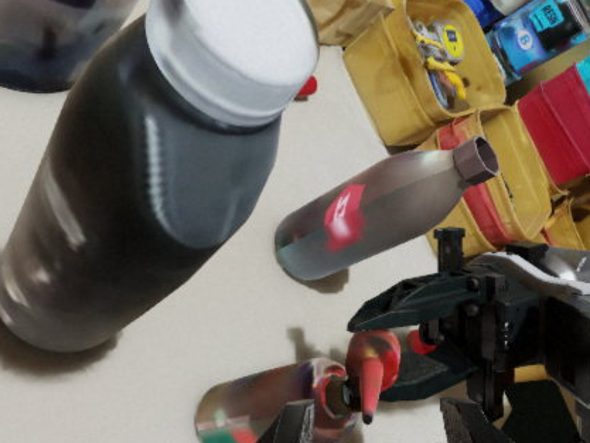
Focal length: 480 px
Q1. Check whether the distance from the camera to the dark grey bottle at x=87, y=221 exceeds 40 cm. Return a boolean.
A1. false

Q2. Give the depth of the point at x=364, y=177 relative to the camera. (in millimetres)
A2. Close to 350 mm.

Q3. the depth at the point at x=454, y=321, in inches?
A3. Maybe 10.2 in.

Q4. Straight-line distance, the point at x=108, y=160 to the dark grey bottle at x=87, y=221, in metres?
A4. Looks like 0.030 m.

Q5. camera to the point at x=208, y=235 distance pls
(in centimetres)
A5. About 17.1 cm.

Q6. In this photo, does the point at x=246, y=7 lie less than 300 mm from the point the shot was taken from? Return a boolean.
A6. true

